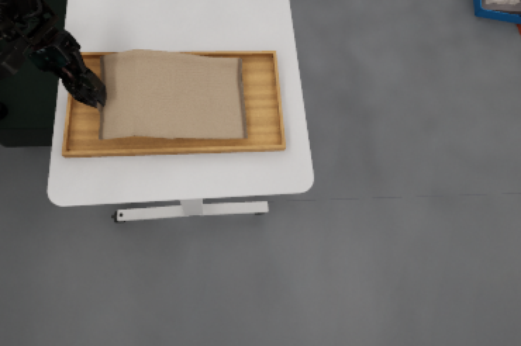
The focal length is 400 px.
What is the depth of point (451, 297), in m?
1.612
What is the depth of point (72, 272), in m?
1.517
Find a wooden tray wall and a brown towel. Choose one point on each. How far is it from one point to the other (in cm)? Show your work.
Wooden tray wall: at (203, 151), depth ≈ 90.1 cm
Brown towel: at (138, 103), depth ≈ 86.5 cm
Gap across the image ≈ 17.5 cm
Depth gap = 90.1 − 86.5 = 3.6 cm
Total distance = √(gap across the image² + depth gap²) = √(17.5² + 3.6²) = 17.9 cm
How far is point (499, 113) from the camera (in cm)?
196.1
